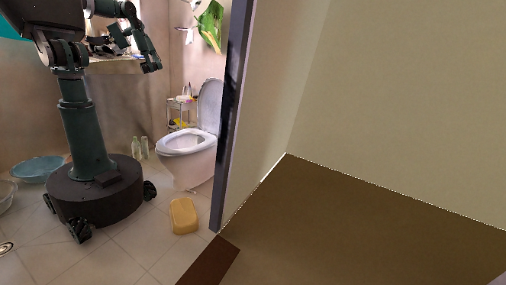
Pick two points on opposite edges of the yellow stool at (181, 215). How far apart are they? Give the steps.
True span ≈ 16.5 cm
Endpoints: (170, 218), (196, 213)
Span in the image = √((196 - 170)² + (218 - 213)²) = 26 px
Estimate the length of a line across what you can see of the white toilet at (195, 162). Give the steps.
True span ≈ 47.9 cm
Endpoints: (179, 130), (205, 181)
Span in the image = √((205 - 179)² + (181 - 130)²) = 57 px
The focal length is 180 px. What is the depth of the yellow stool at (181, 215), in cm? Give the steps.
Distance = focal length × true span / span in the image = 180 × 16.5 / 26 = 114.2 cm
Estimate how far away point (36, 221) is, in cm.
105.6
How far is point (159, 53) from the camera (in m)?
1.671
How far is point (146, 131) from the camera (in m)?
1.824
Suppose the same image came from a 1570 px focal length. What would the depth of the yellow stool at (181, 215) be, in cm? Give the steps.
Distance = focal length × true span / span in the image = 1570 × 16.5 / 26 = 996.3 cm
